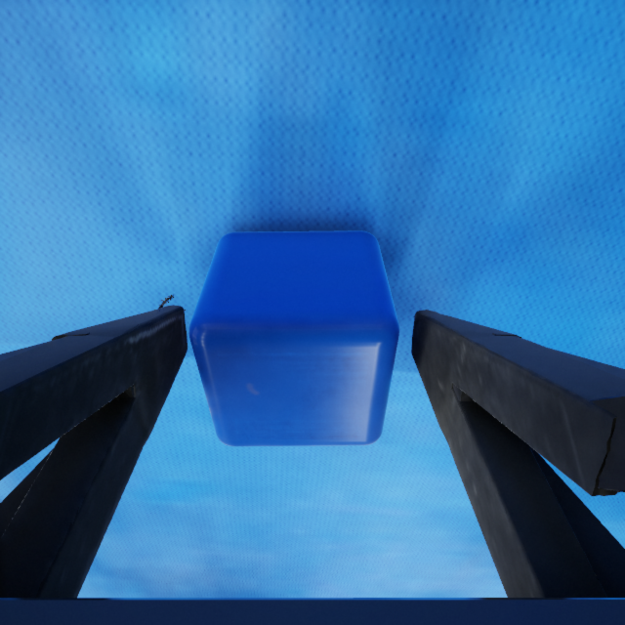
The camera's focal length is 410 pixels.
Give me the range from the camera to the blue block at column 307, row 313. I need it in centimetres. Approximately 7.7 centimetres.
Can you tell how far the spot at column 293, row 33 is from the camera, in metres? Approximately 0.079 metres.
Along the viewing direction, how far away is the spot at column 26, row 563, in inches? I'd say 2.4 inches.
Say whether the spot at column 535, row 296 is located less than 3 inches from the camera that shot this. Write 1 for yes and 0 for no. 0
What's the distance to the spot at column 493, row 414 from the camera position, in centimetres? It's about 6.8 centimetres away.
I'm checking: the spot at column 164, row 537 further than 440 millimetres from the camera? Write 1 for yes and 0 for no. 0
